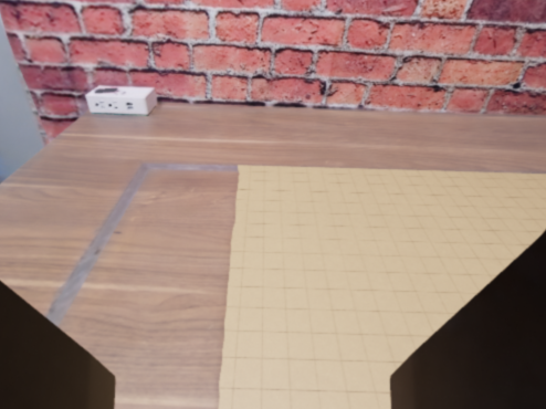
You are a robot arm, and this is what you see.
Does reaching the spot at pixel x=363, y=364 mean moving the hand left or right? Right
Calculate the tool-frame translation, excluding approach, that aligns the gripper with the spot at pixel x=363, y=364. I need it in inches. Right: 3.9 in, down: 4.2 in
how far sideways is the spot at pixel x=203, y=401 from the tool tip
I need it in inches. Left: 1.9 in
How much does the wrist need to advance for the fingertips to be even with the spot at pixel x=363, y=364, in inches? About 8.9 in
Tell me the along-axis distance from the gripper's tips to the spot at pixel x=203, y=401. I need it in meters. About 0.201 m
